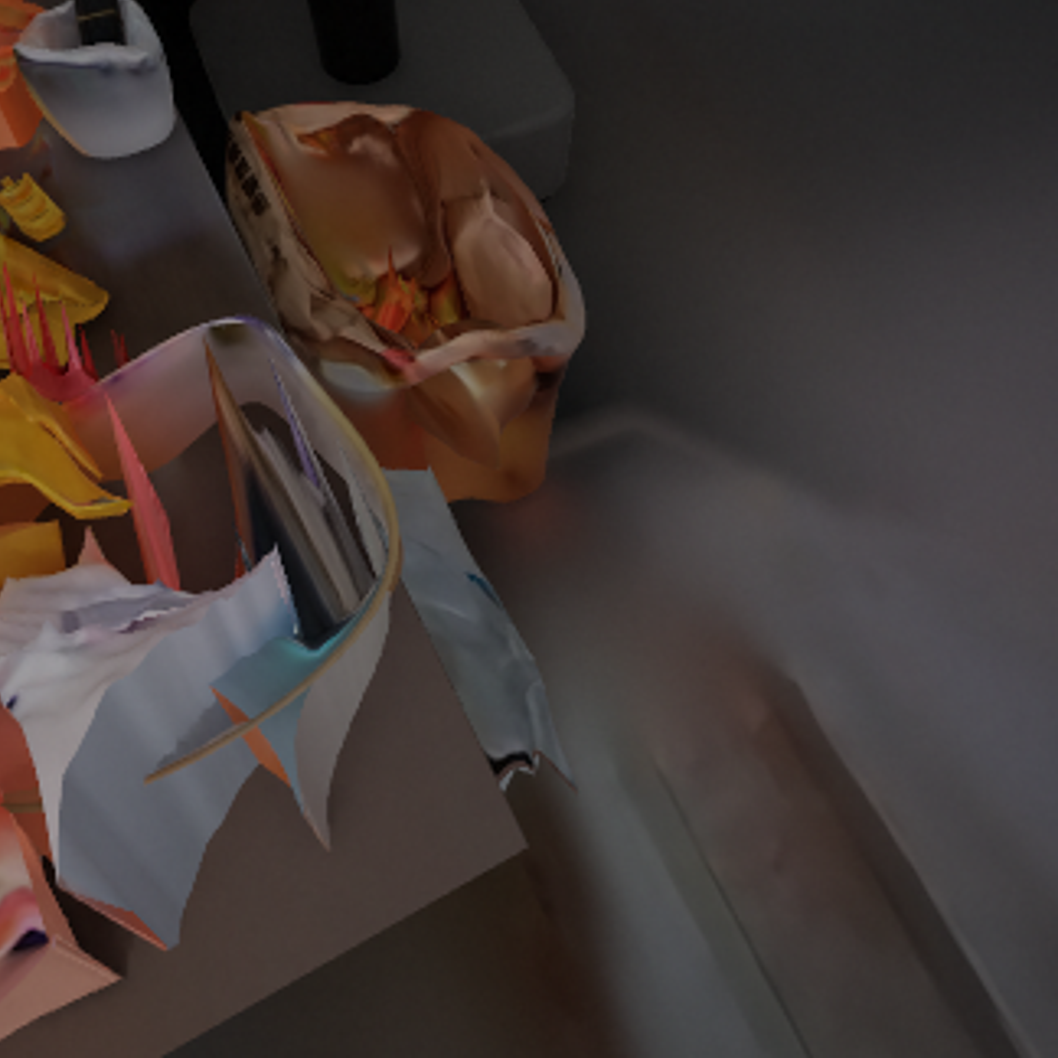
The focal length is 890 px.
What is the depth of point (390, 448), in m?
1.108
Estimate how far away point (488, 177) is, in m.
1.064
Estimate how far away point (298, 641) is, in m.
0.582
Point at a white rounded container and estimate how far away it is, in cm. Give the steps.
Location: (76, 93)
Edge pixels: (68, 3), (128, 153)
Size in pixels = sqrt((128 - 68)^2 + (153 - 3)^2) = 162 px
True size: about 13.5 cm
Distance from the camera = focal length * true size / size in pixels = 890 * 13.5 / 162 = 74.2 cm
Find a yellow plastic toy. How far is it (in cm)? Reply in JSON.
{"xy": [80, 298], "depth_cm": 71.7}
